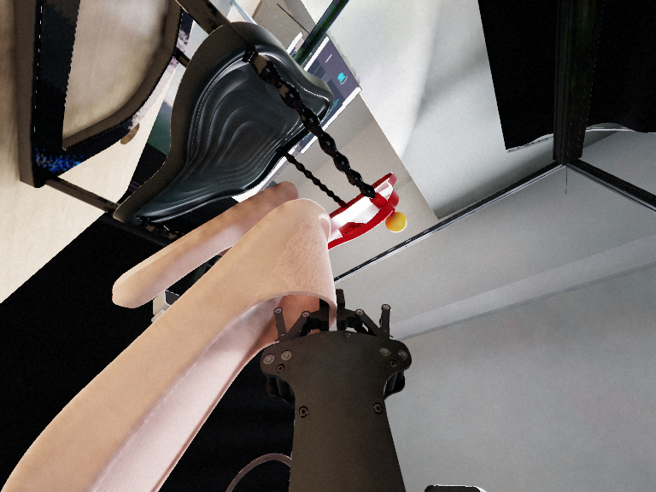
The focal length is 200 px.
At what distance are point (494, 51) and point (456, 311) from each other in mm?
1659

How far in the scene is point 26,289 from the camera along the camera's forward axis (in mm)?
901

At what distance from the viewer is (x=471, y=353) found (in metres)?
1.541

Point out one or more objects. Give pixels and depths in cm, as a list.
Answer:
- pink slipper [253, 208]: 24.6 cm

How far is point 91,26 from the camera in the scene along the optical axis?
0.173m

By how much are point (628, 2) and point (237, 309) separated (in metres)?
1.737

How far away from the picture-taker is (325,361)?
11.5cm

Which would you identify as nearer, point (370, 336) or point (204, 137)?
point (370, 336)

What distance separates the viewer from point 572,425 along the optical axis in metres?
1.108

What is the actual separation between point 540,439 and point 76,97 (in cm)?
219.3

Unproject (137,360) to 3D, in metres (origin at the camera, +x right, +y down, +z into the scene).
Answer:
(-0.078, 0.047, 0.081)

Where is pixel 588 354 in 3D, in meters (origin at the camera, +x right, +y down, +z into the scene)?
(1.560, 0.646, 1.183)

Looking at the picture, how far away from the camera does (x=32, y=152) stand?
0.604 feet

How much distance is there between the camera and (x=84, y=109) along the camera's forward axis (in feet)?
0.739

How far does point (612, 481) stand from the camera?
966 mm

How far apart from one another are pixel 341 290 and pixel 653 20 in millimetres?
1658

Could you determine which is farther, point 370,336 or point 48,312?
point 48,312

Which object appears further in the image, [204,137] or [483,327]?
[483,327]
